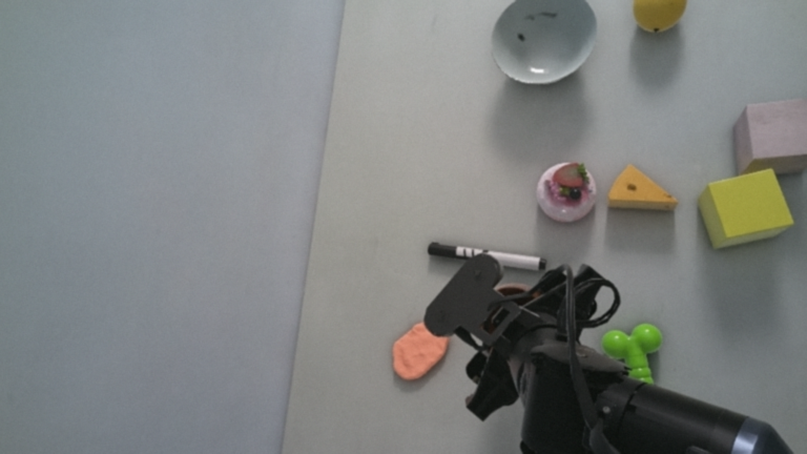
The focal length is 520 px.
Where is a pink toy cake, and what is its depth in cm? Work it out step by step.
Pixel: (573, 197)
Endpoints: (537, 192), (595, 192)
Apparent size = 595 - 537 = 58 px
True size: about 6.5 cm
Distance = focal length * true size / apparent size = 520 * 6.5 / 58 = 58.3 cm
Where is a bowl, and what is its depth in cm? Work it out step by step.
Pixel: (531, 33)
Endpoints: (490, 42), (595, 42)
Apparent size = 595 - 490 = 105 px
True size: about 12.6 cm
Distance = focal length * true size / apparent size = 520 * 12.6 / 105 = 62.4 cm
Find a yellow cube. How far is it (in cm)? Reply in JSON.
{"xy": [739, 205], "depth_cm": 52.5}
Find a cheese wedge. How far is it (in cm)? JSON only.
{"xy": [627, 192], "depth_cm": 58.9}
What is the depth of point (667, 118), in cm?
62.4
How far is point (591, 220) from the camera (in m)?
0.628
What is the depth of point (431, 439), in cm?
63.4
